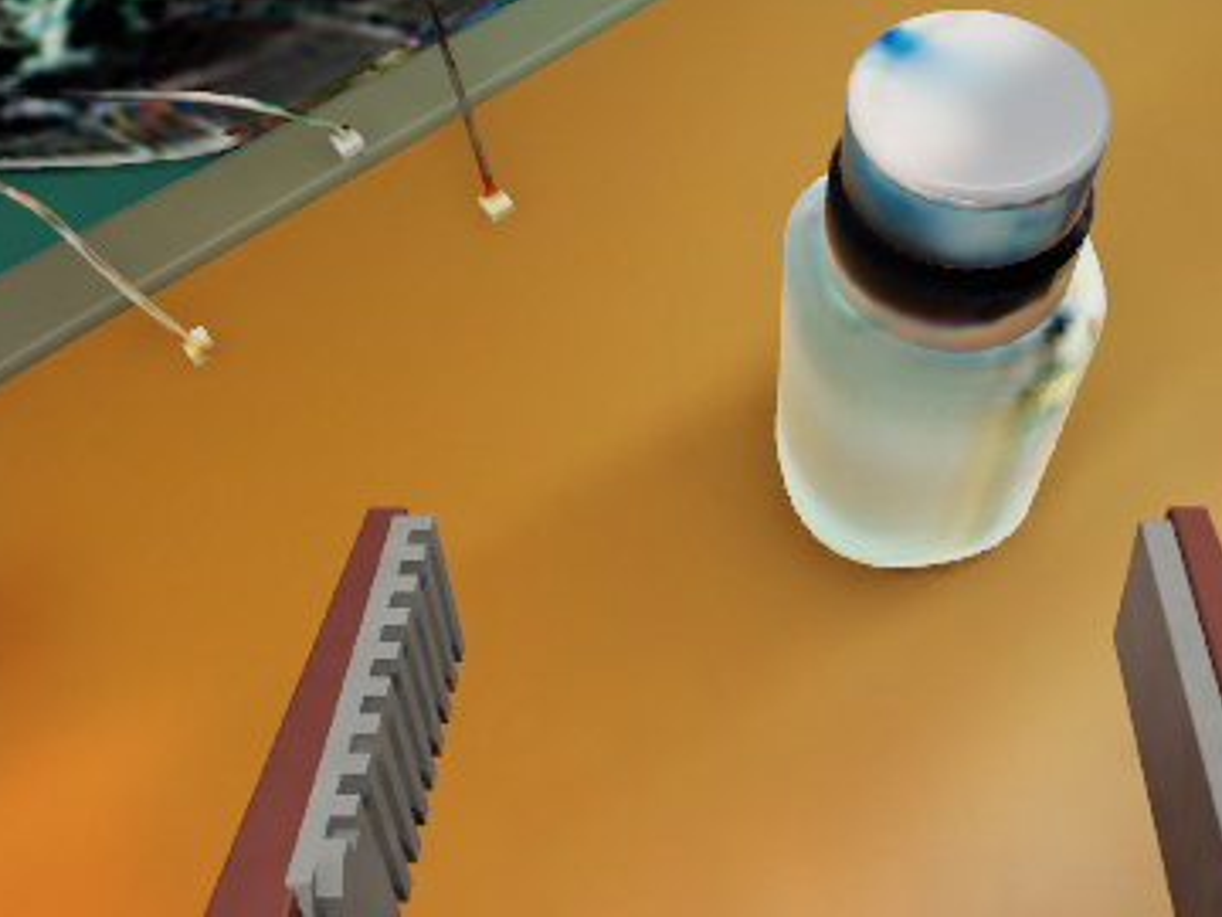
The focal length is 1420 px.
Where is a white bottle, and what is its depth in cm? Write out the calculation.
Pixel: (938, 351)
Opposite edges: (781, 336), (1075, 395)
Apparent size = sqrt((1075 - 781)^2 + (395 - 336)^2) = 300 px
Real size ≈ 5.7 cm
Distance from the camera = focal length * real size / apparent size = 1420 * 5.7 / 300 = 27.0 cm
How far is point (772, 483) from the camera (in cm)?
32.8
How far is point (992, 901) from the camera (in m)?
0.28
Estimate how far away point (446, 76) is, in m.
0.38
